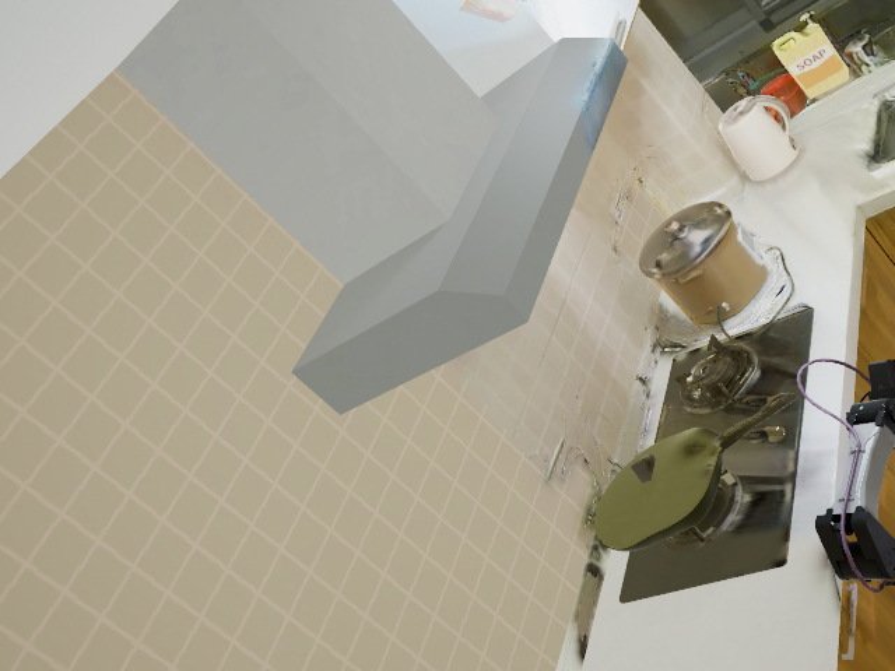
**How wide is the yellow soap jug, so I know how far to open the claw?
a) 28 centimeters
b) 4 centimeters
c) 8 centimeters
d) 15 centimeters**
d)

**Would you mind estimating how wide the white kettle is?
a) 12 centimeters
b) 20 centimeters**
b)

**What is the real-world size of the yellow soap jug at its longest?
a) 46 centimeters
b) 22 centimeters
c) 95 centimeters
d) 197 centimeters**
b)

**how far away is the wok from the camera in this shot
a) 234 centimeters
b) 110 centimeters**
a)

